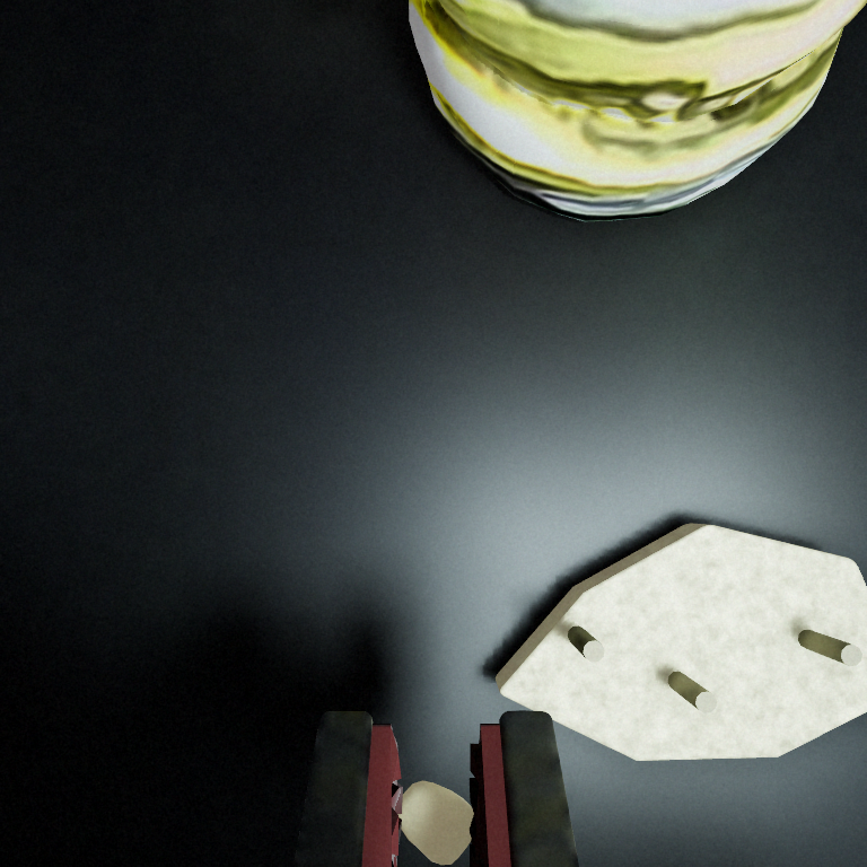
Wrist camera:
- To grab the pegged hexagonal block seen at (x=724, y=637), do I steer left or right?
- Right.
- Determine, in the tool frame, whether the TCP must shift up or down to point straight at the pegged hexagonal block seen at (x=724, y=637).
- Down.
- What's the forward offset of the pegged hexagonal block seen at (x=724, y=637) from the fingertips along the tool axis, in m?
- Approx. 0.039 meters.
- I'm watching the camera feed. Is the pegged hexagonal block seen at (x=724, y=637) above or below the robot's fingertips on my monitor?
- Above.
